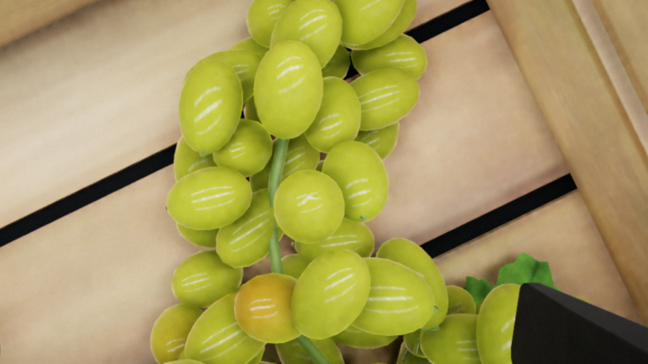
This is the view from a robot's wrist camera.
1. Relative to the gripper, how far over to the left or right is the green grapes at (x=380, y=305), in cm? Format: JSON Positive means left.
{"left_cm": -3.0}
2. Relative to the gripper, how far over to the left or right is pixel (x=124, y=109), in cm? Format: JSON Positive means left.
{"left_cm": 5.3}
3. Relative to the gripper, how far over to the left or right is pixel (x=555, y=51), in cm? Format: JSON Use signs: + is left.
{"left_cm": -9.1}
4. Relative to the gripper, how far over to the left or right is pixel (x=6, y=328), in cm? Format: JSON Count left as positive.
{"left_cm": 9.6}
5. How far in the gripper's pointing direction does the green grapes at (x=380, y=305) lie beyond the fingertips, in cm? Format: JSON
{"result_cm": 5.8}
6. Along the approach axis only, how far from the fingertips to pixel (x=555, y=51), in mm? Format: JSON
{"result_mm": 122}
